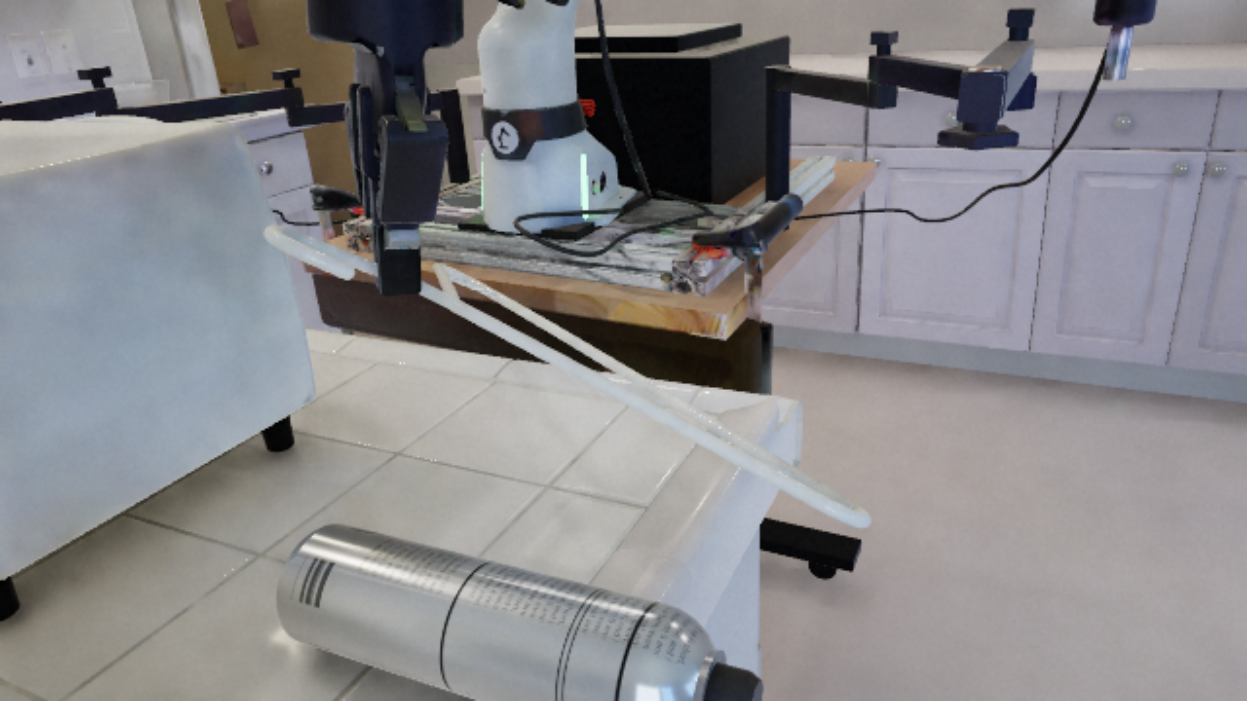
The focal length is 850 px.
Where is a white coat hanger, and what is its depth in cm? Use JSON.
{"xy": [772, 472], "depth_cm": 40.3}
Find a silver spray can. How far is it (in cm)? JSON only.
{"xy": [336, 573], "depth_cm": 35.0}
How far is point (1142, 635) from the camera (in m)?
1.590
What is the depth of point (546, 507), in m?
0.473
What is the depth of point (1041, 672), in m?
1.523
